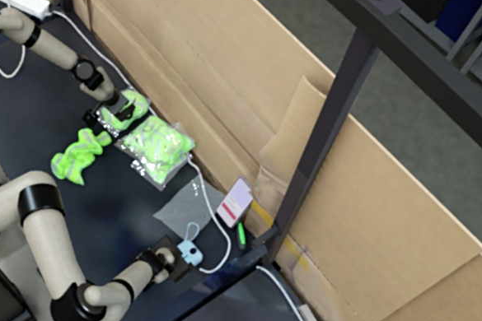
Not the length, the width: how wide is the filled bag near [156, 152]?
Roughly 11 centimetres.
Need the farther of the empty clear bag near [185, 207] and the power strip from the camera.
The power strip is the more distant one.
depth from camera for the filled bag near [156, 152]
Around 159 centimetres.
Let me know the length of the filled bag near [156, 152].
I make the filled bag near [156, 152] about 17 centimetres.
